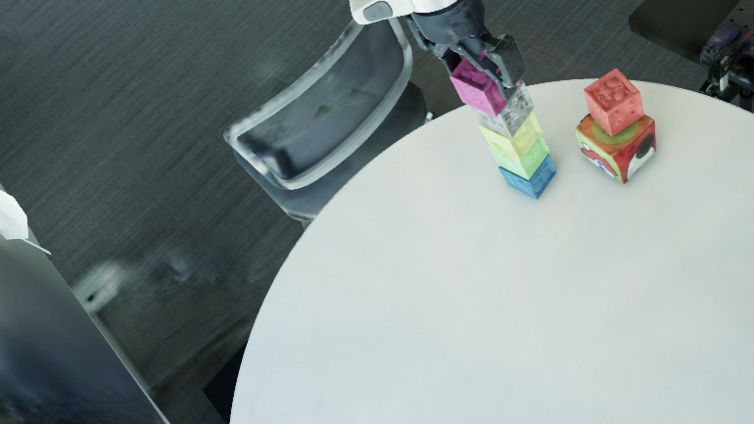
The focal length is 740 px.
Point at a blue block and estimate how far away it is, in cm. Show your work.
Location: (544, 169)
Edges: (508, 185), (555, 173)
Size in the image = √((555 − 508)² + (185 − 173)²) = 49 px
True size ≈ 7.1 cm
Depth = focal length × true size / size in the image = 740 × 7.1 / 49 = 107.2 cm
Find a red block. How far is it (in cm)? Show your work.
Location: (617, 114)
Edges: (599, 79), (629, 125)
Size in the image = √((629 − 599)² + (125 − 79)²) = 55 px
True size ≈ 7.5 cm
Depth = focal length × true size / size in the image = 740 × 7.5 / 55 = 100.9 cm
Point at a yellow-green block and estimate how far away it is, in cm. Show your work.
Location: (530, 128)
Edges: (489, 144), (542, 131)
Size in the image = √((542 − 489)² + (144 − 131)²) = 55 px
True size ≈ 7.4 cm
Depth = focal length × true size / size in the image = 740 × 7.4 / 55 = 99.6 cm
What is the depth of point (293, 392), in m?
1.033
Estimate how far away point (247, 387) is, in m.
1.058
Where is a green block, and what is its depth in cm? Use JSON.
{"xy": [532, 165], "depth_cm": 103.2}
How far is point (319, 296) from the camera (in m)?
1.101
